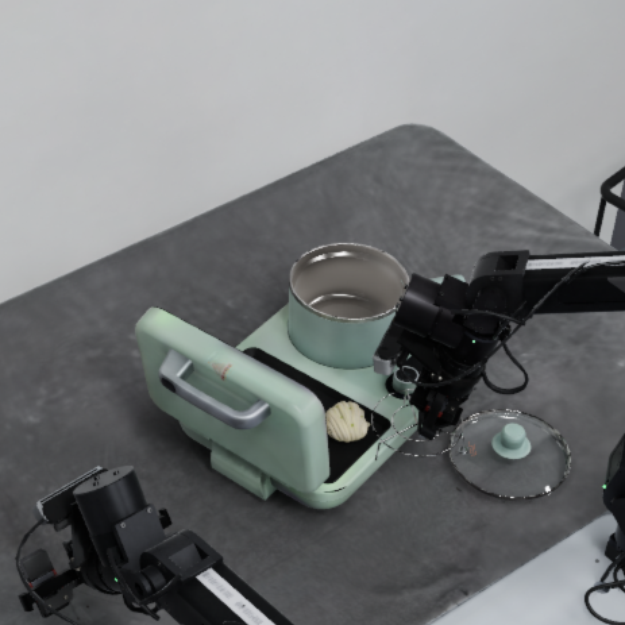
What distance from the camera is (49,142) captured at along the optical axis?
206.2 centimetres

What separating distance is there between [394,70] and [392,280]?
539mm

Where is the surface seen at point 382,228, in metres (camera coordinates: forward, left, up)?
(2.325, -0.107, 0.127)

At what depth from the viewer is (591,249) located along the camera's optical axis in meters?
2.312

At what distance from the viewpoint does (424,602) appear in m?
1.793

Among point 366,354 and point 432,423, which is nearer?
point 432,423

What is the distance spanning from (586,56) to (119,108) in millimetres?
1060

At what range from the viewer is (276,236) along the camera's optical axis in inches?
90.45

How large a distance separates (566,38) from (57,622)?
1499 millimetres

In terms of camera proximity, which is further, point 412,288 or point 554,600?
point 554,600

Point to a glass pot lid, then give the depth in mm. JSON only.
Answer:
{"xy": [492, 444], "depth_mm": 1956}

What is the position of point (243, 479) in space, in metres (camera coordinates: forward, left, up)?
(1.877, 0.084, -0.204)

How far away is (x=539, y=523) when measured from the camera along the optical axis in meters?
1.894

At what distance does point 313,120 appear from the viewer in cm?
240.2

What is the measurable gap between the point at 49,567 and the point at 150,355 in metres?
0.366

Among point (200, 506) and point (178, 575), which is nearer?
point (178, 575)

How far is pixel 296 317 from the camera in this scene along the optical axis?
1.998 meters

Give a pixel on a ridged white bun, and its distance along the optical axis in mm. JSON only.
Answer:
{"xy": [348, 420], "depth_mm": 1895}

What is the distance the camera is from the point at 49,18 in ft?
6.382
